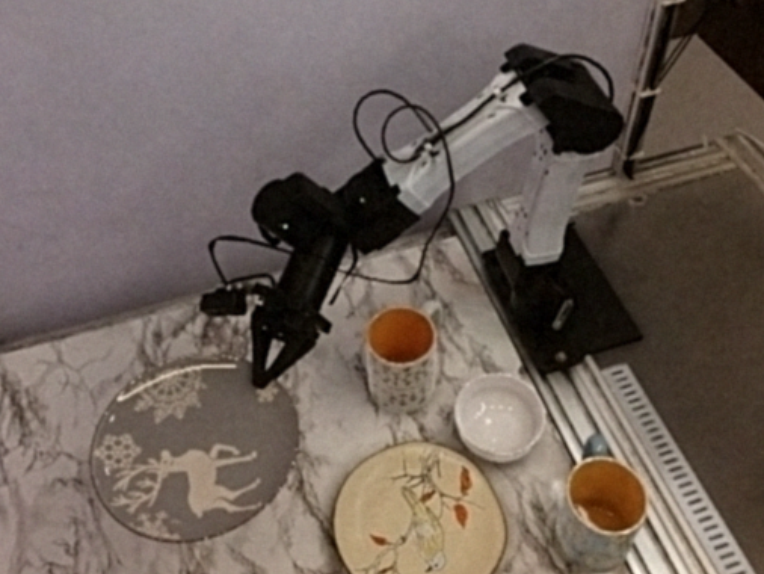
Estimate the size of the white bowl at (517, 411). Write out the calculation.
Actual size ~ 11.3 cm
Edges: (466, 383), (531, 448)
Size in the image = sqrt((531 - 466)**2 + (448 - 383)**2) = 92 px
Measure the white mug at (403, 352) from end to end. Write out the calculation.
Actual size ~ 13.8 cm
Edges: (403, 307), (403, 412)
Size in the image = 412 - 307 = 105 px
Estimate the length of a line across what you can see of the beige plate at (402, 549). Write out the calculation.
Actual size ~ 19.3 cm
Edges: (344, 564), (493, 490)
Size in the image = sqrt((493 - 344)**2 + (564 - 490)**2) = 166 px
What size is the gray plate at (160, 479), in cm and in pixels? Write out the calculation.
Actual size ~ 21.3 cm
Edges: (98, 495), (291, 399)
Size in the image = sqrt((291 - 98)**2 + (495 - 399)**2) = 216 px
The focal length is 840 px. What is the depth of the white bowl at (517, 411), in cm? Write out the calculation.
Distance = focal length * actual size / size in the image = 840 * 11.3 / 92 = 103.2 cm
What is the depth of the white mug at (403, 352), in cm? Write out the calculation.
Distance = focal length * actual size / size in the image = 840 * 13.8 / 105 = 110.4 cm
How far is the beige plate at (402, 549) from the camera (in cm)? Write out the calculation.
Distance = focal length * actual size / size in the image = 840 * 19.3 / 166 = 97.7 cm
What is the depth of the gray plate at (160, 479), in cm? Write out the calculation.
Distance = focal length * actual size / size in the image = 840 * 21.3 / 216 = 82.8 cm
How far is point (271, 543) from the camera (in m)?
0.989
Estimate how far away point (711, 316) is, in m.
1.182
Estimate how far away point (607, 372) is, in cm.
112.7
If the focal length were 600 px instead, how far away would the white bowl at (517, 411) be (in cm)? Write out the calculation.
Distance = focal length * actual size / size in the image = 600 * 11.3 / 92 = 73.7 cm
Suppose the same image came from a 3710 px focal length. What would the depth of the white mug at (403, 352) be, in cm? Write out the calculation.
Distance = focal length * actual size / size in the image = 3710 * 13.8 / 105 = 487.6 cm
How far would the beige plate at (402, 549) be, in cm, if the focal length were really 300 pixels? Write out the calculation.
Distance = focal length * actual size / size in the image = 300 * 19.3 / 166 = 34.9 cm
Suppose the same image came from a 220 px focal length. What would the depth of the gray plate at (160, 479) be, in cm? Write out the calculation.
Distance = focal length * actual size / size in the image = 220 * 21.3 / 216 = 21.7 cm
